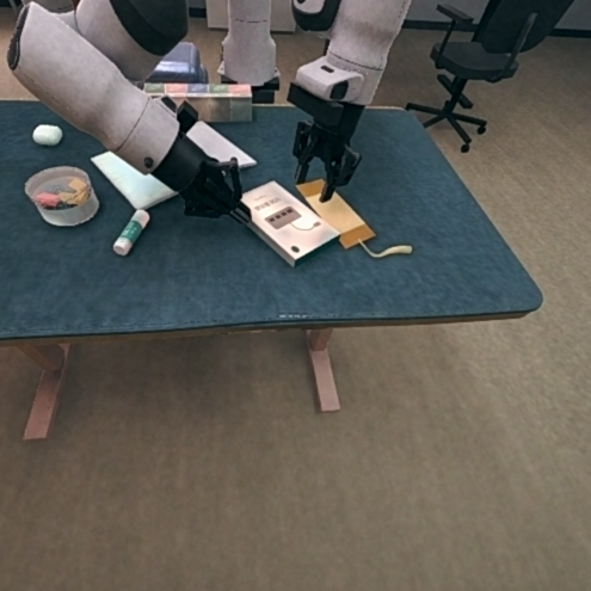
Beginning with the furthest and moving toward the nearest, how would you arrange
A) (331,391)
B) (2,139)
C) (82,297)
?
1. (331,391)
2. (2,139)
3. (82,297)

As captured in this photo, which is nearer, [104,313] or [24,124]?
[104,313]

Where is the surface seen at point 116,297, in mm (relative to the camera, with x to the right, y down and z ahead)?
(-282, 4, 498)

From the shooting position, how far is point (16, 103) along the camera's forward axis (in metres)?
0.805

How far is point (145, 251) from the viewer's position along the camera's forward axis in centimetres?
56.3

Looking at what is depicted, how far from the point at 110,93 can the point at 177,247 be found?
250 millimetres

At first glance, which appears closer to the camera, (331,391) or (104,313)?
(104,313)

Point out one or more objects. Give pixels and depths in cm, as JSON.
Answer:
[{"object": "flat tan strip", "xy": [342, 211], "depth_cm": 67.7}]

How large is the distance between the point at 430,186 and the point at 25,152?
89.7 centimetres

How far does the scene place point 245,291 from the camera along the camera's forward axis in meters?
0.535

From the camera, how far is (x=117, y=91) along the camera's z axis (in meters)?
0.380

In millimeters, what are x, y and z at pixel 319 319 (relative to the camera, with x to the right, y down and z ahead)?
(37, 38, 522)

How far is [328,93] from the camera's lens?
0.470 m

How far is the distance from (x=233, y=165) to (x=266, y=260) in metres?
0.167

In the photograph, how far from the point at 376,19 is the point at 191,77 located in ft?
2.444

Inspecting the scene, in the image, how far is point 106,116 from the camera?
38.2cm

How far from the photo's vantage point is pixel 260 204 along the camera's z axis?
2.088 feet

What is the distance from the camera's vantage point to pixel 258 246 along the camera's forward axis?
601mm
